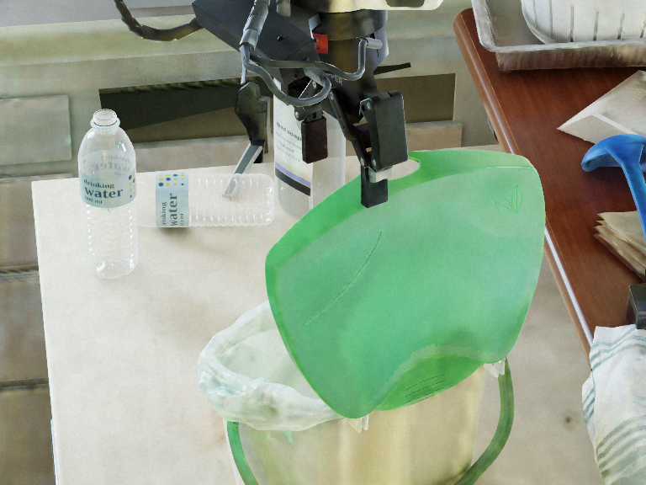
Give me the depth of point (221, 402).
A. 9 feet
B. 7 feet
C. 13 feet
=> B.
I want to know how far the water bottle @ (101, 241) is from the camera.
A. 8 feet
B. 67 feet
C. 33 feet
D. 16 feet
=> A.
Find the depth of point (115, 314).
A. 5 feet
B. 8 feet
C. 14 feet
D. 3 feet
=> B.
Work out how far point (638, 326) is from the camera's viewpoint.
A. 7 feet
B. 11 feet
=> A.
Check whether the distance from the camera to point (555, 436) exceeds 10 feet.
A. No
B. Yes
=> A.
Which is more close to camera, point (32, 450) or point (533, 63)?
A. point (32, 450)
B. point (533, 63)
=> B.
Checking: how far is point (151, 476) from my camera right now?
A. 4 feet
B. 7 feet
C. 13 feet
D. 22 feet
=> B.
